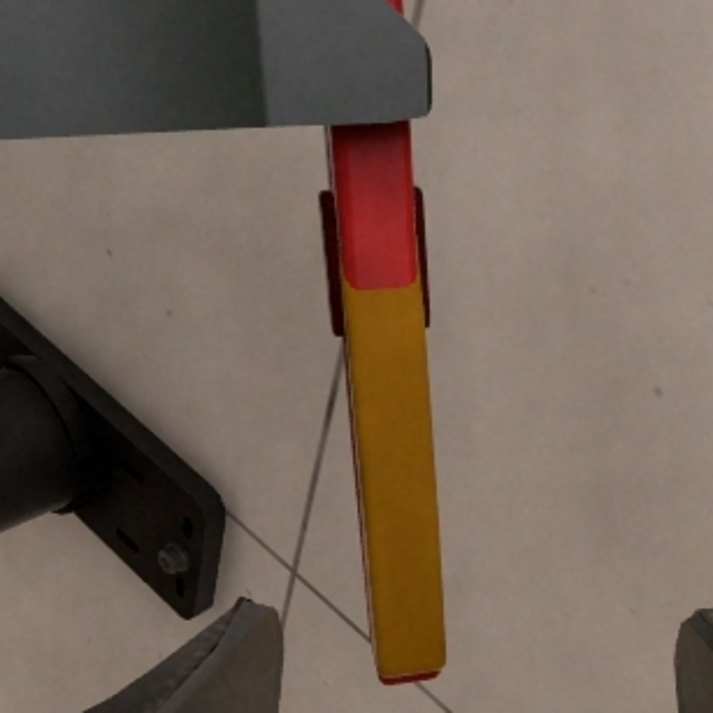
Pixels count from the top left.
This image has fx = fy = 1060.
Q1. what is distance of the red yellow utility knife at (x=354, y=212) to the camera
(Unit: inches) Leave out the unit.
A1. 7.7

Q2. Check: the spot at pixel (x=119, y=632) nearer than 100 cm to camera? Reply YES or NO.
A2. YES

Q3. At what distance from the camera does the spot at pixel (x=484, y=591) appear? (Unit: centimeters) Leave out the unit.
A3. 32.5

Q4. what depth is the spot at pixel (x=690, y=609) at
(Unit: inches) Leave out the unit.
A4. 10.6

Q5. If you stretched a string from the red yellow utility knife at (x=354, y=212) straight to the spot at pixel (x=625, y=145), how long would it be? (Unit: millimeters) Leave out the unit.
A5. 82

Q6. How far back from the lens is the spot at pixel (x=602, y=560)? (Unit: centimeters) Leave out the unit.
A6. 28.6

